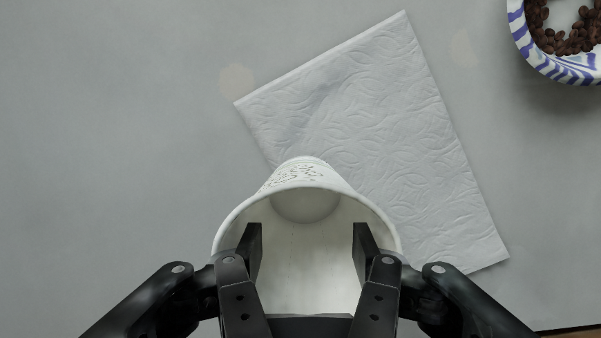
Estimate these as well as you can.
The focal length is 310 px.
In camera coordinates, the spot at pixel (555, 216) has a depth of 322 mm.
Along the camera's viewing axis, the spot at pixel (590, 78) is 248 mm out.
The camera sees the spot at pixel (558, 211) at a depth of 321 mm.
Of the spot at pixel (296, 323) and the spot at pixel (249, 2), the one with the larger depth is the spot at pixel (249, 2).
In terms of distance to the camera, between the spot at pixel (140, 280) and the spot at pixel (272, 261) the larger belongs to the spot at pixel (140, 280).
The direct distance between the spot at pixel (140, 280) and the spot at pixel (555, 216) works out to 457 mm.
